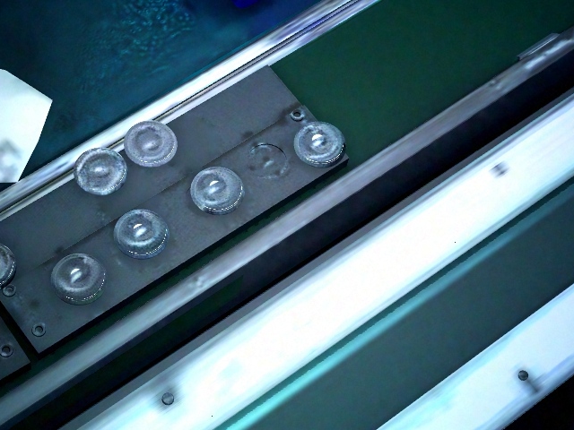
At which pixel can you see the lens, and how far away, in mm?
(326, 137), 1099 mm

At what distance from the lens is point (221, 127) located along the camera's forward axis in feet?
3.621

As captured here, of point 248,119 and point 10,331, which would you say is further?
point 248,119

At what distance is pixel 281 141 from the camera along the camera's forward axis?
1101 mm

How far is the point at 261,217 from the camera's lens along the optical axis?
108.0 centimetres

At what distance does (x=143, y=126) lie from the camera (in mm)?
1087

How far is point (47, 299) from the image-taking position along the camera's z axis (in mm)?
1023

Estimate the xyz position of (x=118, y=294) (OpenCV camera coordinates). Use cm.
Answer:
(-11.5, 5.4, 103.1)

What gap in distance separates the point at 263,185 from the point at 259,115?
61mm

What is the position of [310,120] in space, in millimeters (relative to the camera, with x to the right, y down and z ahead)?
(17, -69, 1112)

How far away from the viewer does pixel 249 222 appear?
1.072 m

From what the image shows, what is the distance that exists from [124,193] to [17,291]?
106 millimetres

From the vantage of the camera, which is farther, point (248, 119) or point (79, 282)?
point (248, 119)

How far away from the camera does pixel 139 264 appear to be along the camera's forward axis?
3.421ft

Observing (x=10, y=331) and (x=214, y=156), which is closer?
(x=10, y=331)

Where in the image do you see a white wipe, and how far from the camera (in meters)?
[9, 118], 1.098 meters

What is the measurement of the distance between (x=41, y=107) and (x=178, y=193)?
126 millimetres

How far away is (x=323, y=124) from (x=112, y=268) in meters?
0.190

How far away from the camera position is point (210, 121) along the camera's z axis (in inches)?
43.50
